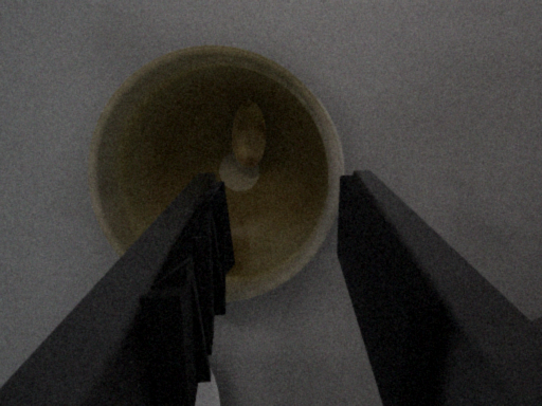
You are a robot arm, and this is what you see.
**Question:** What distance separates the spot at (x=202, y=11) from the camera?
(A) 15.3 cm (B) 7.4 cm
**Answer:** A

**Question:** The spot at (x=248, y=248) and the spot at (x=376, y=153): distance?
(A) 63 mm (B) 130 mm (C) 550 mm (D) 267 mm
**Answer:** A

